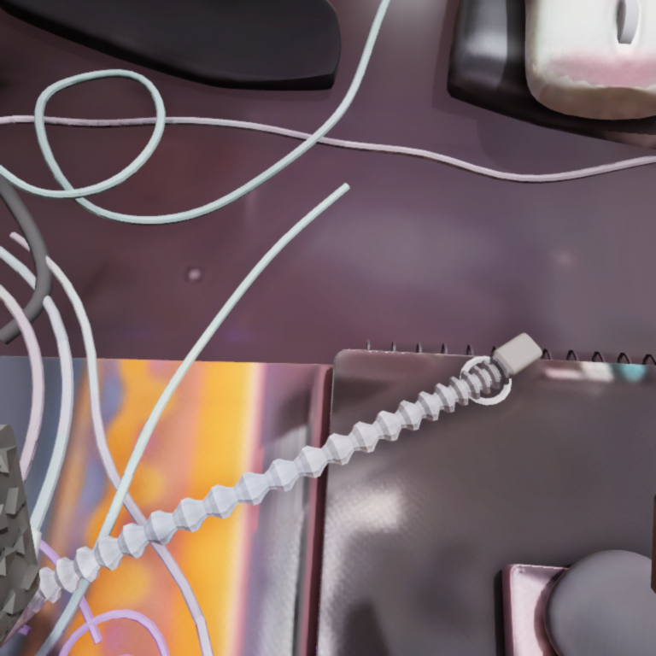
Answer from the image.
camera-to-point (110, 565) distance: 6.3 inches.
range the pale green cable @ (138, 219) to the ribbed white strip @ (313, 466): 4.9 inches.
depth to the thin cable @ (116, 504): 6.9 inches.
